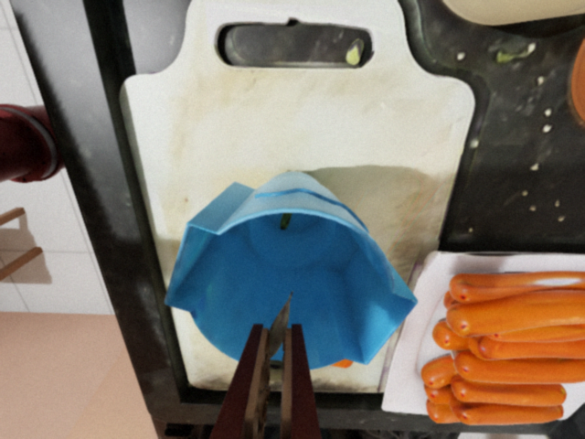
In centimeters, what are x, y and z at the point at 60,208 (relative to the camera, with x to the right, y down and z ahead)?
(-114.4, -5.6, 137.5)

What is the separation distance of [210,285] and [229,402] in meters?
0.084

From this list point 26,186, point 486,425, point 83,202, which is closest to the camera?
point 83,202

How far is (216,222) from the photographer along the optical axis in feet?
0.379

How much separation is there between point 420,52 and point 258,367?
21.1cm

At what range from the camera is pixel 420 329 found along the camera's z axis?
0.908 feet

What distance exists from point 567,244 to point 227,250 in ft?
0.988

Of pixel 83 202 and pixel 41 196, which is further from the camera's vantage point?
pixel 41 196

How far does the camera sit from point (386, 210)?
231 mm

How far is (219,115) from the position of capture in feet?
0.652

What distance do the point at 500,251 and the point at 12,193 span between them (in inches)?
74.53

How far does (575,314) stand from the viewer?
22.0cm

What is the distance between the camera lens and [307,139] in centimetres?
20.6

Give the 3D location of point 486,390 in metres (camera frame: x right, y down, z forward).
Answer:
(0.191, 0.167, 0.273)

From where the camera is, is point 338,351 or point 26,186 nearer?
point 338,351

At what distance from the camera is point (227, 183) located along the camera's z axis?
0.727 feet

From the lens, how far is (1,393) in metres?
1.262
